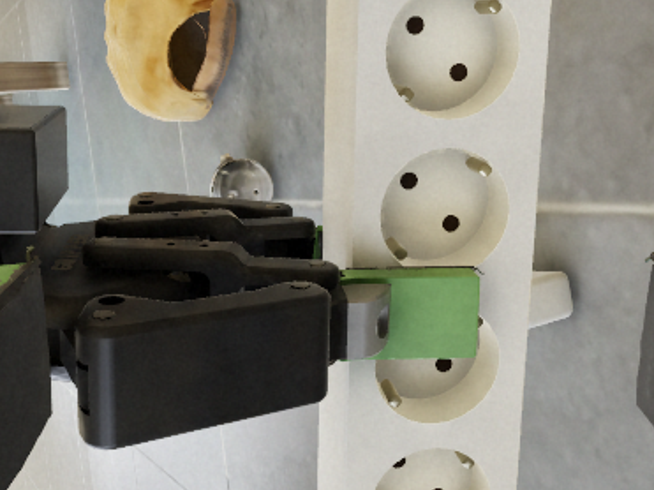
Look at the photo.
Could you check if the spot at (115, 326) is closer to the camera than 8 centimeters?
No.
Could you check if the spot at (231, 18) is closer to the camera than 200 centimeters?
Yes.
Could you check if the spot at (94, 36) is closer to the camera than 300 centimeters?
Yes.
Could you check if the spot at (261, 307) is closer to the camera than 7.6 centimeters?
No.
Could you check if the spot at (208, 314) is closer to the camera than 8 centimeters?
No.
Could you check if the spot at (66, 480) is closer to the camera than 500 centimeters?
Yes.
